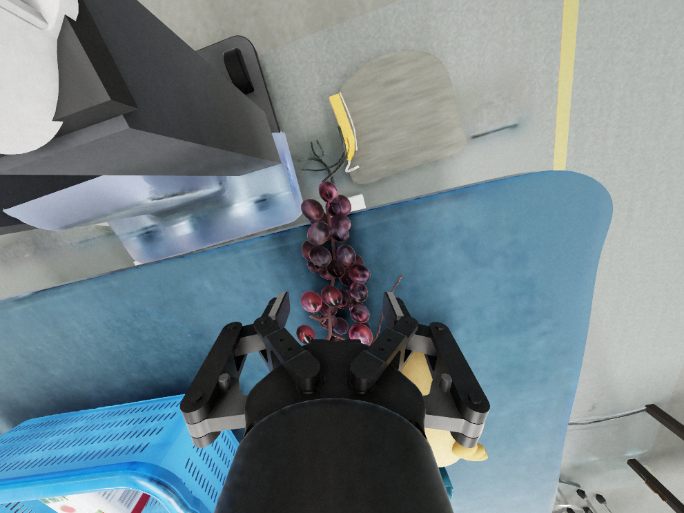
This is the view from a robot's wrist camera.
Need depth of the point at (375, 206) from the camera. Measure in m. Number only. -> 0.209
Guess how far the point at (242, 453) is from the lens. Measure in m. Number only. -> 0.065
The point at (108, 282) and the point at (62, 422): which one is nearer to the camera? -> point at (108, 282)
